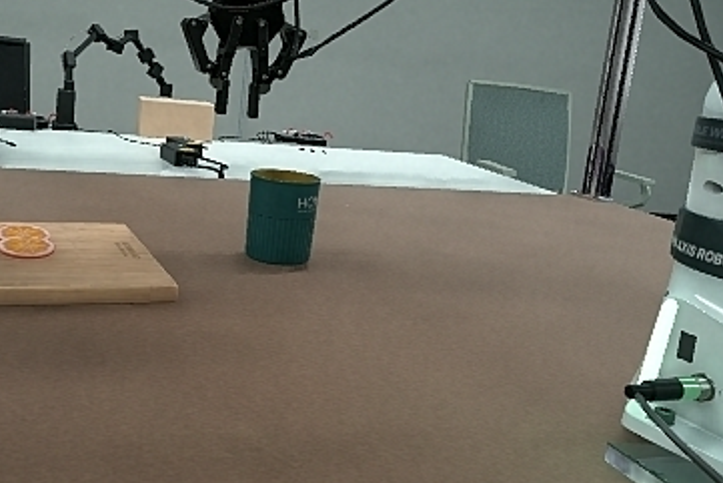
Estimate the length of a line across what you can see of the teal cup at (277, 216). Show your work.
Real span ~ 7.5 cm
Opposite edges: (248, 213), (314, 221)
Span in the image = sqrt((314 - 248)**2 + (221 - 213)**2) = 66 px
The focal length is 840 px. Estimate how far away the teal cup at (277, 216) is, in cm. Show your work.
Depth = focal length * real span / span in the image = 840 * 7.5 / 66 = 95.5 cm
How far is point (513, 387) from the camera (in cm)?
66.5
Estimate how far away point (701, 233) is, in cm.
53.5
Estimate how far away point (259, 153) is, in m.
1.929
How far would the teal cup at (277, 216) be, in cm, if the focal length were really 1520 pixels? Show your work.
Depth = focal length * real span / span in the image = 1520 * 7.5 / 66 = 172.7 cm
